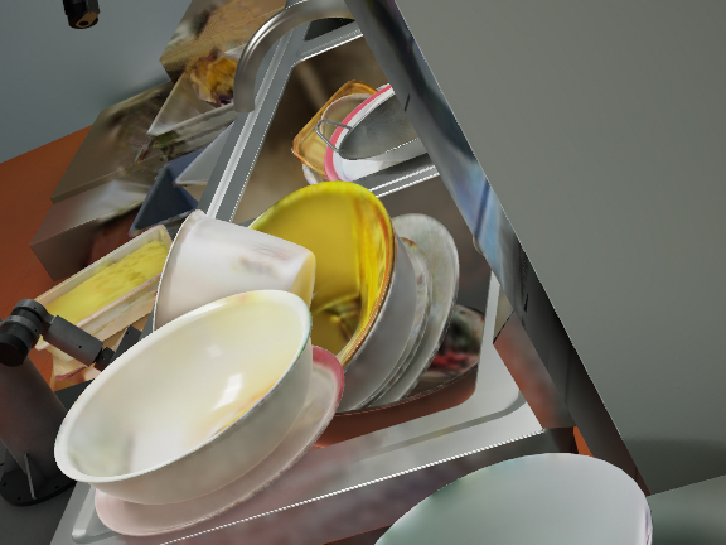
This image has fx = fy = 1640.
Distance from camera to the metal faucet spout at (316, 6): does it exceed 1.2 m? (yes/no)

Yes

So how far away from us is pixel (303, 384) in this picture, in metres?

Approx. 1.60 m

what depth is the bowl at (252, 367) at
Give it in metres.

Approx. 1.76 m

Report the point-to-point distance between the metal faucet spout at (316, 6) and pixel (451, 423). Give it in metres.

Approx. 0.43 m

